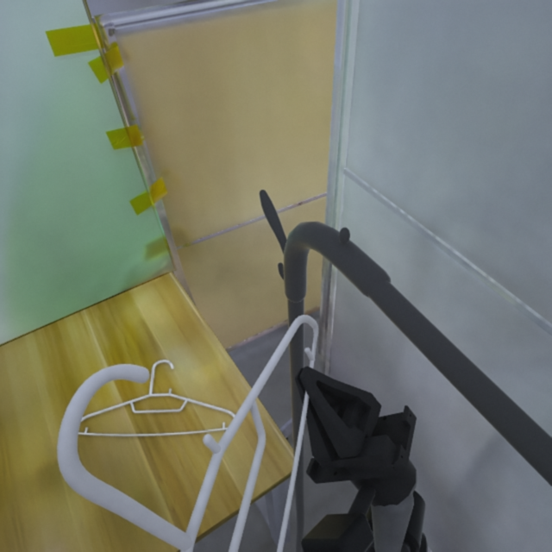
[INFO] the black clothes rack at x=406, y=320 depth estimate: 290 mm
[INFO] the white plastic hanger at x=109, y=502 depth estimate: 173 mm
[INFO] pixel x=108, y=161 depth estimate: 1117 mm
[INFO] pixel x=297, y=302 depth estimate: 464 mm
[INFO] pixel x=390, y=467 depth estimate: 348 mm
